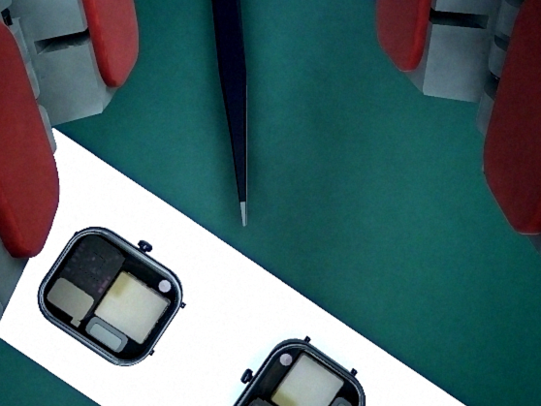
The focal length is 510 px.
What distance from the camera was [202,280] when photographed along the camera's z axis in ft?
0.606

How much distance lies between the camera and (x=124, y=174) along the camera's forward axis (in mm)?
184

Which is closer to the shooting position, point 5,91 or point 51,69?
point 5,91

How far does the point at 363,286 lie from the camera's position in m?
0.188

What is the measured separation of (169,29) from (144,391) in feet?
0.433

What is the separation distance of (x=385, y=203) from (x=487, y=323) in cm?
5.7

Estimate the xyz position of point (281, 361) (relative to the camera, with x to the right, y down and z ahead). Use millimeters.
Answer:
(4, 55, 177)

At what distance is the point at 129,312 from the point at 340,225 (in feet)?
0.265

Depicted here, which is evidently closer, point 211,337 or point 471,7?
point 471,7

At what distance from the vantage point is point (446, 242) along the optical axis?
0.620 feet

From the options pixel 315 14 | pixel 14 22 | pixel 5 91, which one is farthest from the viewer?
pixel 315 14

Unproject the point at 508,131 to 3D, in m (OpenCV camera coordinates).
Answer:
(0.034, -0.010, 0.075)

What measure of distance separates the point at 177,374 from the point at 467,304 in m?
0.108

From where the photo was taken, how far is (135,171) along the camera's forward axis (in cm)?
18.4

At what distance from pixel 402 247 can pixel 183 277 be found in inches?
3.16

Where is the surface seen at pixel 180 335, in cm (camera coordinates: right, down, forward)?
(-3.3, 4.8, 18.5)

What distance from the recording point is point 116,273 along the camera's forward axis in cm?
17.6

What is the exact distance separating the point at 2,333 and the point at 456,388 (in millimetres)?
167

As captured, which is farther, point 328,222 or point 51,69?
point 328,222

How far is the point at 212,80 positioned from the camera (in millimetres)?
184

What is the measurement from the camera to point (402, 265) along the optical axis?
18.9cm

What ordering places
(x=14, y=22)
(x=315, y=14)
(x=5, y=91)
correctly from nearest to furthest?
(x=5, y=91)
(x=14, y=22)
(x=315, y=14)

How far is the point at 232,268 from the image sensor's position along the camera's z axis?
7.28 inches
